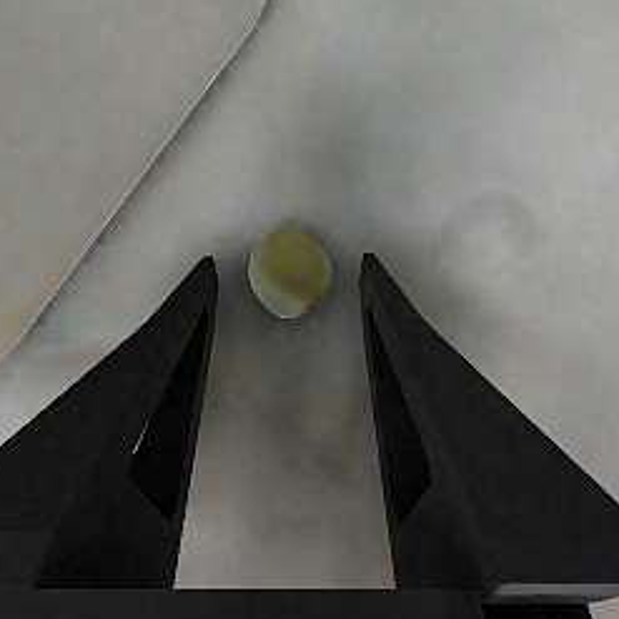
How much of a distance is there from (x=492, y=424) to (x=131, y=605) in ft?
0.170

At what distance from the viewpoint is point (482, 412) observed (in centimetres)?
7.0

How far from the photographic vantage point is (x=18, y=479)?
0.063 m

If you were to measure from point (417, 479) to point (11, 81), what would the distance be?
11.9cm

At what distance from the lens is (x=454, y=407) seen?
2.79 inches

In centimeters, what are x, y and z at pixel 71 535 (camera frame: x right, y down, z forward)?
(-3.1, 2.5, 6.2)

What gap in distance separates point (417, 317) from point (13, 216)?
93 millimetres

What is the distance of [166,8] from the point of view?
7.2 centimetres

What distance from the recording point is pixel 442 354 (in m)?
0.080

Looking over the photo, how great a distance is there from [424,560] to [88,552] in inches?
2.16

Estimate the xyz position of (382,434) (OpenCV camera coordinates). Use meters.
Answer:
(0.018, 0.024, 0.111)

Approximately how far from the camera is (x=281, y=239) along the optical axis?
0.402ft

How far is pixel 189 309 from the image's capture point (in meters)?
0.098

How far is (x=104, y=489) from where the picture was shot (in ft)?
0.227

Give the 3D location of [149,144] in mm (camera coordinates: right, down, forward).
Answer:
(-52, -57, 112)

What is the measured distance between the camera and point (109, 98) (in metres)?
0.079
